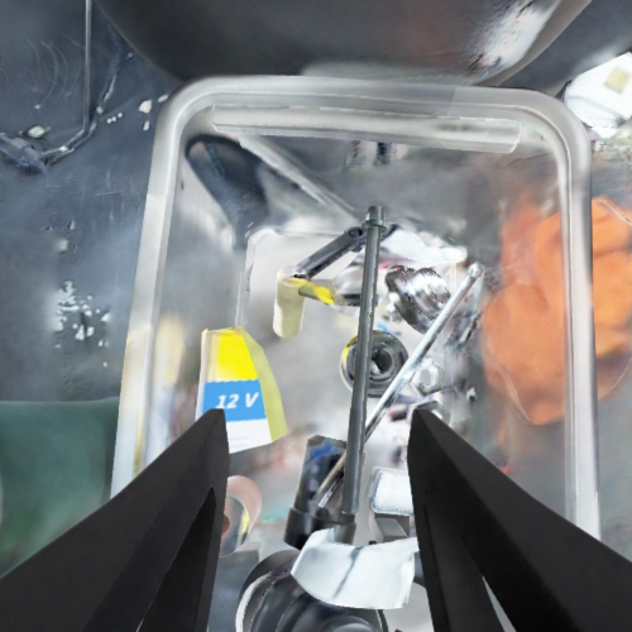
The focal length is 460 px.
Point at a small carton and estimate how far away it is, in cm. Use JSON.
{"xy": [259, 416], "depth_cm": 21.9}
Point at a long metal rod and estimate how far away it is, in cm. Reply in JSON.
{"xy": [376, 219], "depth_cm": 26.2}
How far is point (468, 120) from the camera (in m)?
0.22
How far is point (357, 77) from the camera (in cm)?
22.1
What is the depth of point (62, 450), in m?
0.17
